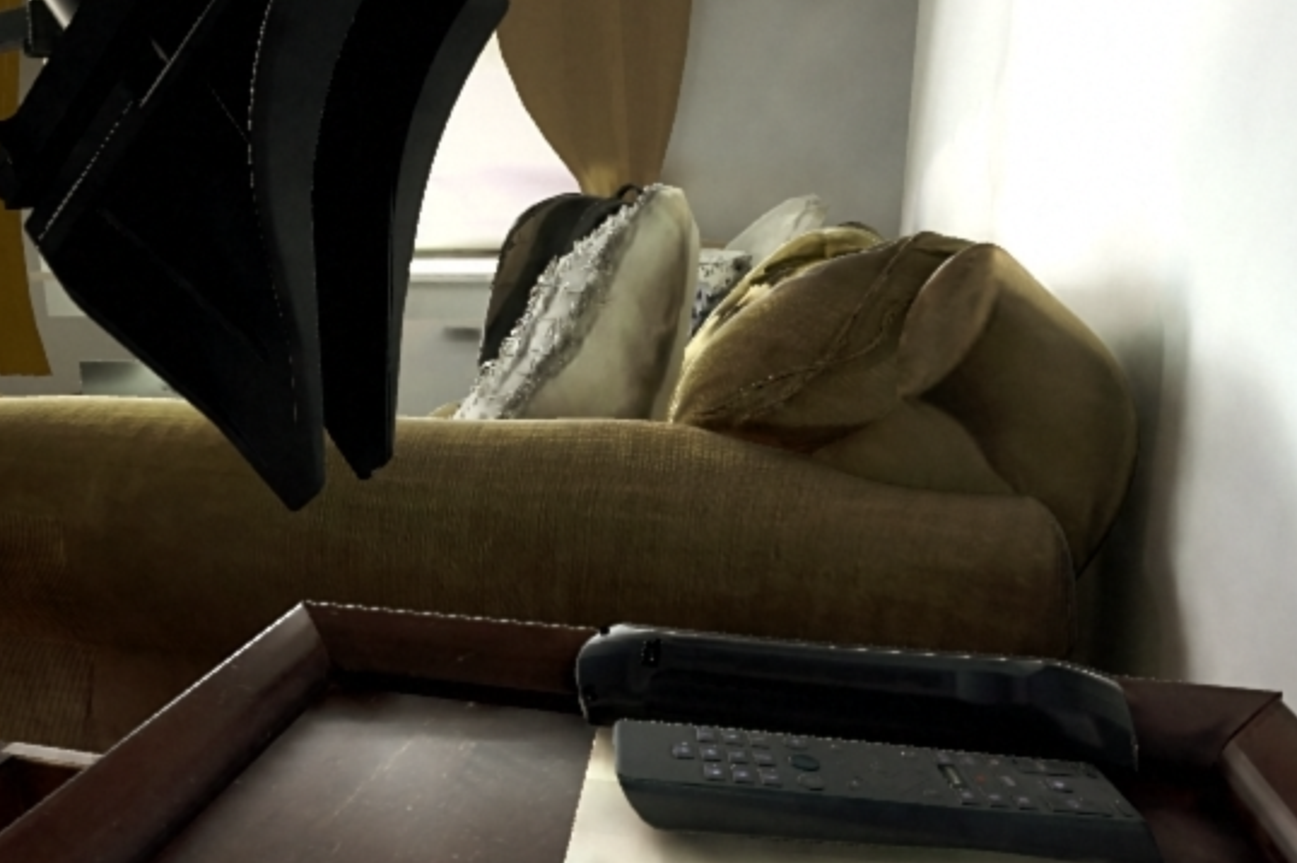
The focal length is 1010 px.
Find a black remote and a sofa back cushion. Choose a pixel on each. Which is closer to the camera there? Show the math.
Black remote: pixel (736, 767), depth ~ 34.6 cm
Sofa back cushion: pixel (840, 329), depth ~ 70.4 cm
Comparison: 34.6 < 70.4
Closer to the camera: black remote
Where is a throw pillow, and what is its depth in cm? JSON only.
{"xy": [567, 360], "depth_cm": 92.3}
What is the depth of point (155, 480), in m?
0.79
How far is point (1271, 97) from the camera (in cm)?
53.1
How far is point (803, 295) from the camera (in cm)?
72.4
